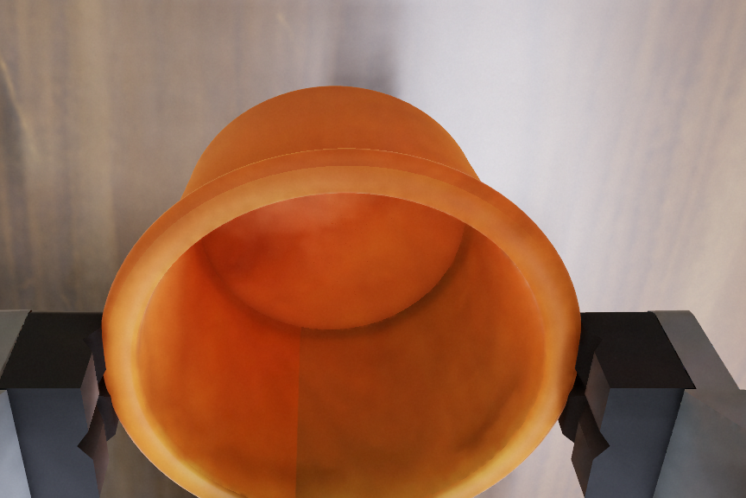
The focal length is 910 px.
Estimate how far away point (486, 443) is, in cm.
12.6
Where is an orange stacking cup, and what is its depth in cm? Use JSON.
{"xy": [369, 244], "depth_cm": 14.8}
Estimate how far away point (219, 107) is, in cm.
23.5
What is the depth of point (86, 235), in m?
0.256
